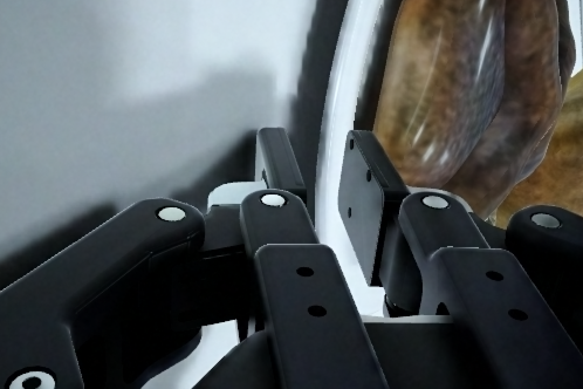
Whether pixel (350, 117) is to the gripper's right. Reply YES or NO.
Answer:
YES
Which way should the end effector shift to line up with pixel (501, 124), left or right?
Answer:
right
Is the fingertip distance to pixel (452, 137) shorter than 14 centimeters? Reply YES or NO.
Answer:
YES
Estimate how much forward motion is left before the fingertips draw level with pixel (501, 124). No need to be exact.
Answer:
2 inches
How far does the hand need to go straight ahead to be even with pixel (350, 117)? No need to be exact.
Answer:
1 inch
